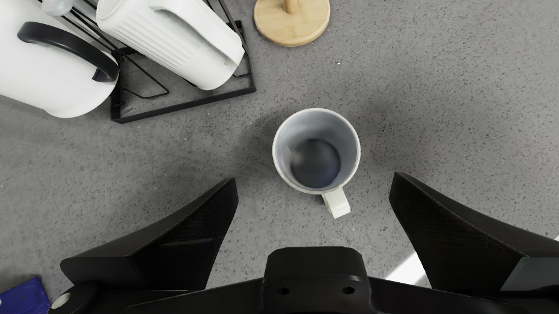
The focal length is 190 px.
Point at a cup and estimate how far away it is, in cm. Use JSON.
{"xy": [315, 145], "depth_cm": 26.8}
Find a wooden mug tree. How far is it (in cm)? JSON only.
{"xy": [301, 8], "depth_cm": 31.4}
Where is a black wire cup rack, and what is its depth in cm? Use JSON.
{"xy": [63, 3], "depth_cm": 14.4}
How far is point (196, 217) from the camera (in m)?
0.082
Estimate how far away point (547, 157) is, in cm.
25.2
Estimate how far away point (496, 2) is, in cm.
31.2
